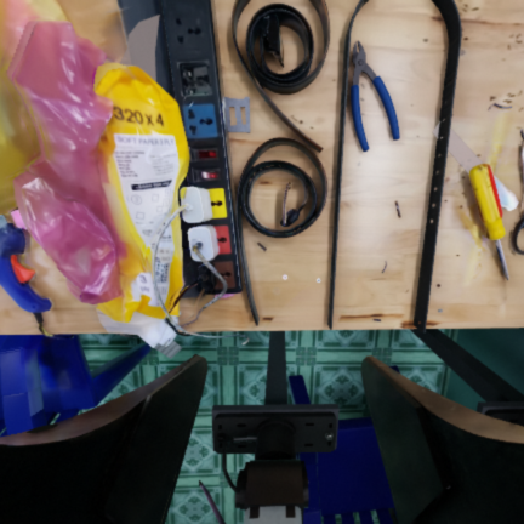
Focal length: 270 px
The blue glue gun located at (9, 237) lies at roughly 36.1 cm from the camera.
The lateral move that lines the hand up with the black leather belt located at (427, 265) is 20.8 cm right.
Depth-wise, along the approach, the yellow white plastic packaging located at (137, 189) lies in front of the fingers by 17.3 cm.
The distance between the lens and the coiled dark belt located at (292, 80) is 33.9 cm.
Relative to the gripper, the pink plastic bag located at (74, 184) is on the left.
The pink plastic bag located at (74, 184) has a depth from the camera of 29.7 cm.
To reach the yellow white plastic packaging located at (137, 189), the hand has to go left.
